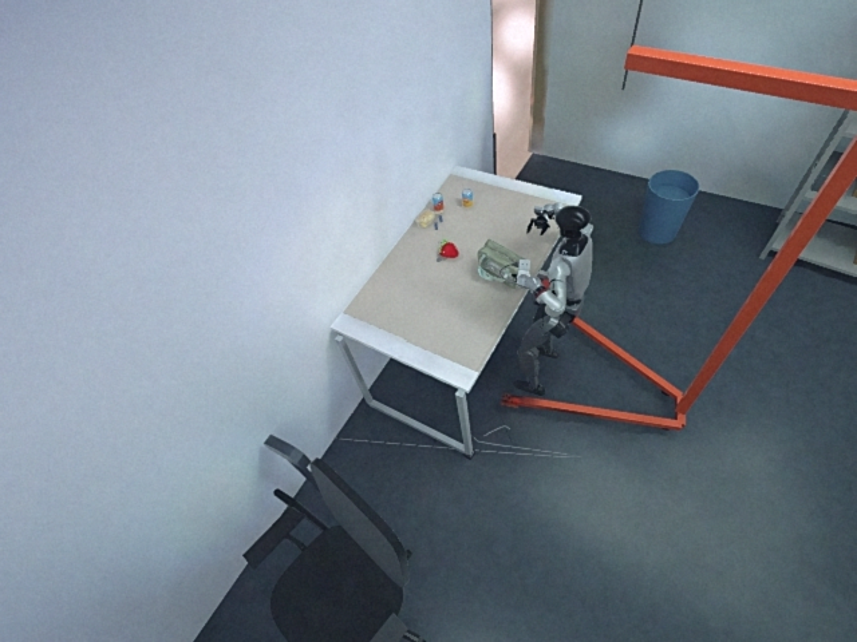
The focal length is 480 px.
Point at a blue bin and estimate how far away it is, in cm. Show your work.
Pixel: (670, 191)
Endpoints: (645, 195), (685, 215)
Apparent size = √((685 − 645)² + (215 − 195)²) = 45 px
Actual size ≈ 28.9 cm
Depth = focal length × actual size / apparent size = 480 × 28.9 / 45 = 308.3 cm
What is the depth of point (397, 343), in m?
2.278
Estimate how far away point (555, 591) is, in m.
2.270
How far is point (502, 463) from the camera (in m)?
2.655
